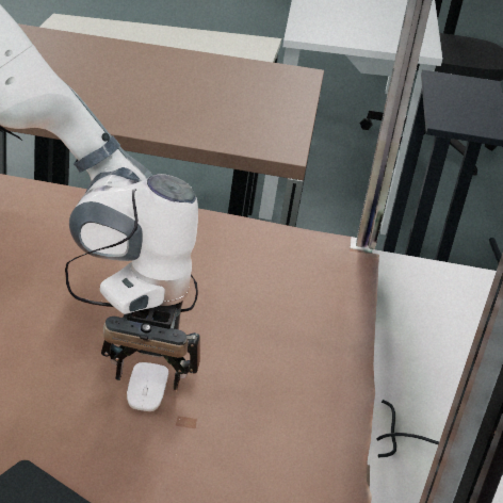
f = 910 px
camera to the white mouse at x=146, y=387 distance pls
1.43 meters

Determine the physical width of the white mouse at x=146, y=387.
0.06 meters

